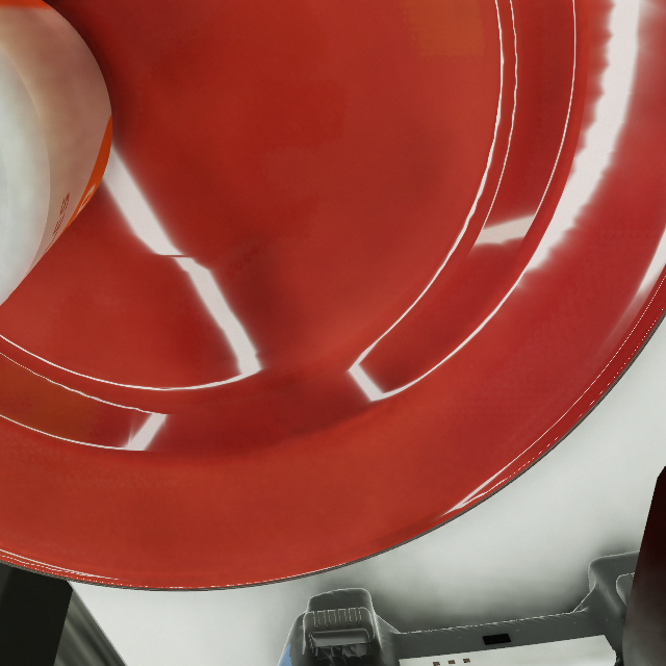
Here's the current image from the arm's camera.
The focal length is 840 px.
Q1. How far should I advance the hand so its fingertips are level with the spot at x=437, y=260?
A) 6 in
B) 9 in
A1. A)

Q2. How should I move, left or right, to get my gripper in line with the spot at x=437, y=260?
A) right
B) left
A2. A)

